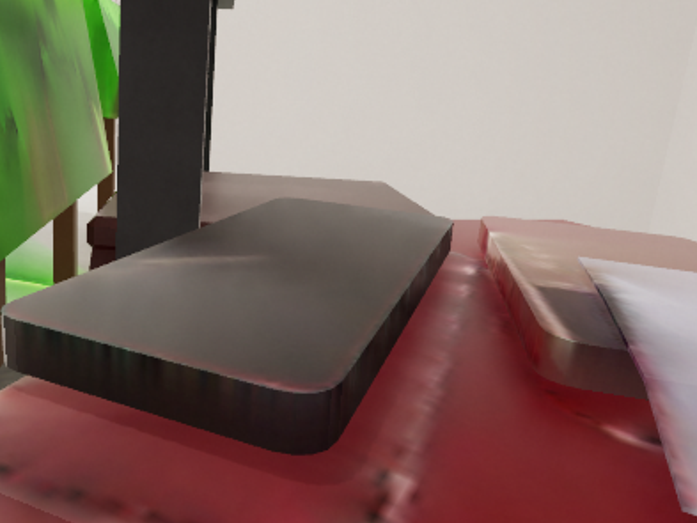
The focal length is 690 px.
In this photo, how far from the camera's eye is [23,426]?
0.315ft

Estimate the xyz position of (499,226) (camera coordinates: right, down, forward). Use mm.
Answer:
(49, -12, 245)

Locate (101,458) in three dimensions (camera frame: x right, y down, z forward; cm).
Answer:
(-3.4, 2.8, 9.1)

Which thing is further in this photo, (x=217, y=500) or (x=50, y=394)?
(x=50, y=394)

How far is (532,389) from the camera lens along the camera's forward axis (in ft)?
0.446

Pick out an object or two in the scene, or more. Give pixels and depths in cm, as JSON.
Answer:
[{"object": "black smartphone", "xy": [250, 350], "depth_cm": 11.0}]

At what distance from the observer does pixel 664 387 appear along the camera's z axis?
0.117m

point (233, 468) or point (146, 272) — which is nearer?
point (233, 468)

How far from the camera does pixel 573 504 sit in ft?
0.323

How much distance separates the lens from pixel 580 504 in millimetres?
99

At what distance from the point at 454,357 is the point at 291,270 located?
4.1cm

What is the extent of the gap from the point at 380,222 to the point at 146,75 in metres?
0.159

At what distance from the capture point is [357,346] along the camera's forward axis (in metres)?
0.117

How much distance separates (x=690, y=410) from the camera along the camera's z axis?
0.113 meters

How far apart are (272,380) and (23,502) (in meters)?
0.038

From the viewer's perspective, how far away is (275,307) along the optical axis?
5.20 inches

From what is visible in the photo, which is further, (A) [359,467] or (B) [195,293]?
(B) [195,293]

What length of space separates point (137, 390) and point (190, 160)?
0.242 meters
